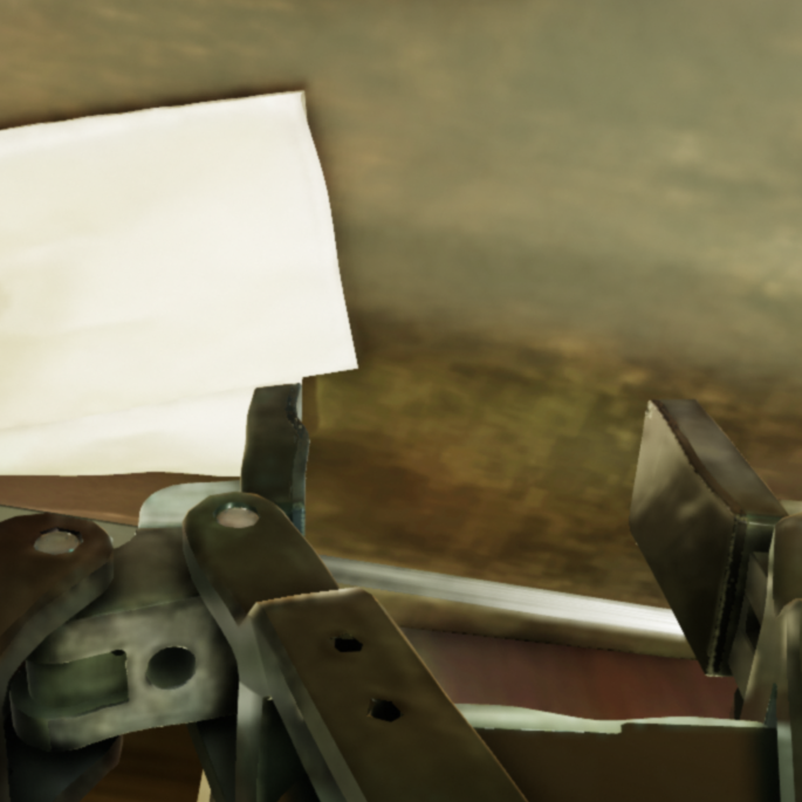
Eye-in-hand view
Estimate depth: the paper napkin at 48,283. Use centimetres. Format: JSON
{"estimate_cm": 34.7}
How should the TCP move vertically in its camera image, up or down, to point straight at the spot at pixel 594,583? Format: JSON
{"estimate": "down"}
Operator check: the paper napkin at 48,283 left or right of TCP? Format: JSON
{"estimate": "left"}
